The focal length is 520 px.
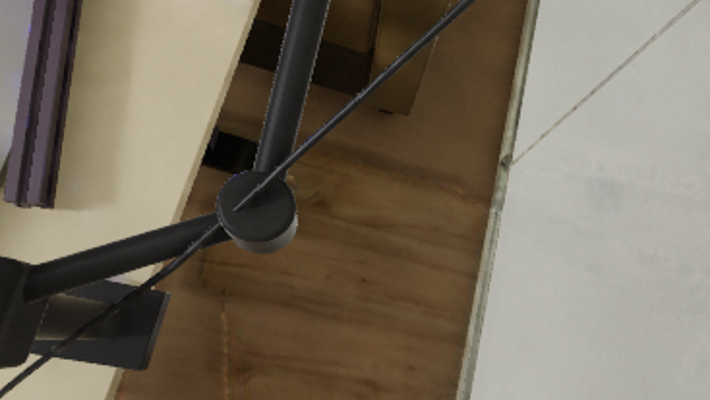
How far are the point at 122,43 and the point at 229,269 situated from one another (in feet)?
2.478

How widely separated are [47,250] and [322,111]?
91.8cm

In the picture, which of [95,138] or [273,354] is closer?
[95,138]

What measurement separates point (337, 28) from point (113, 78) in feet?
1.771

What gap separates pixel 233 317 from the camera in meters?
1.253

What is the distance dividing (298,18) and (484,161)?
115.5cm

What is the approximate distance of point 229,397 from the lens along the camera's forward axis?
120.8cm

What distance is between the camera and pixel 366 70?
3.773 feet

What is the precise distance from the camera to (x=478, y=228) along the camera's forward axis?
1344 mm

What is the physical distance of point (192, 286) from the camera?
1.266 meters

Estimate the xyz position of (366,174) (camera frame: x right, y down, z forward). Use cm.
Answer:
(4.7, -5.8, 136.0)

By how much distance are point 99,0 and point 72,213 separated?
0.685 feet

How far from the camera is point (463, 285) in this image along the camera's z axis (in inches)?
51.28

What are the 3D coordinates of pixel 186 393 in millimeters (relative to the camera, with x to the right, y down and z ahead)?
(-336, 420, 1207)

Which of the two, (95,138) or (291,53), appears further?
(95,138)

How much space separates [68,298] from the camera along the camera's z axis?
42.3 centimetres

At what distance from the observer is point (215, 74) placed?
59.1 cm

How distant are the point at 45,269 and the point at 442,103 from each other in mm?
1216

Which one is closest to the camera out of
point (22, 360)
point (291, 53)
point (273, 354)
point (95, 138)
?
point (291, 53)

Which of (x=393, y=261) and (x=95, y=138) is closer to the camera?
(x=95, y=138)

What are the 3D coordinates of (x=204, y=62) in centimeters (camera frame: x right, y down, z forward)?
(-13.5, -13.1, 59.3)

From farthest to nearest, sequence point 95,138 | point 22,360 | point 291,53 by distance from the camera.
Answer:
point 95,138 → point 22,360 → point 291,53

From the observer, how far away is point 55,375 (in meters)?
0.509
